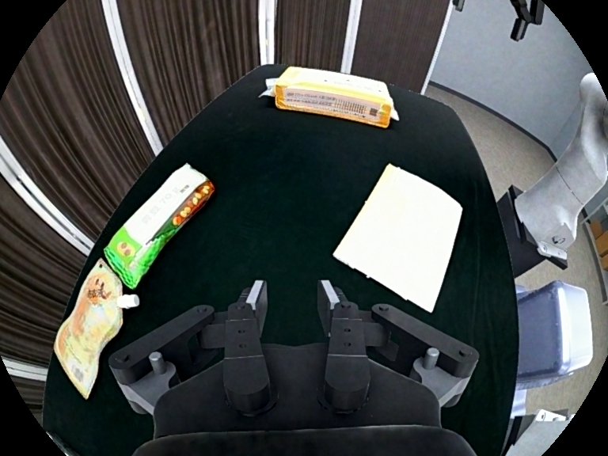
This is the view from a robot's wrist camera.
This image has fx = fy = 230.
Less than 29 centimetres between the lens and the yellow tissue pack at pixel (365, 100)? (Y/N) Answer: N.
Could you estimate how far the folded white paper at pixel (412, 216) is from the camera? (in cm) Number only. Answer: 31.7
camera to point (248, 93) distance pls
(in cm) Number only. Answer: 51.9
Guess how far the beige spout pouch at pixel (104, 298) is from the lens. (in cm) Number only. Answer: 20.8
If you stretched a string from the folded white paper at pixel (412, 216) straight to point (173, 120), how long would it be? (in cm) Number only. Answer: 96.2
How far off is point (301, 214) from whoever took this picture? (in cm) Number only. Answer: 31.7
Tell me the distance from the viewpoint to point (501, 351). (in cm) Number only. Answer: 20.9
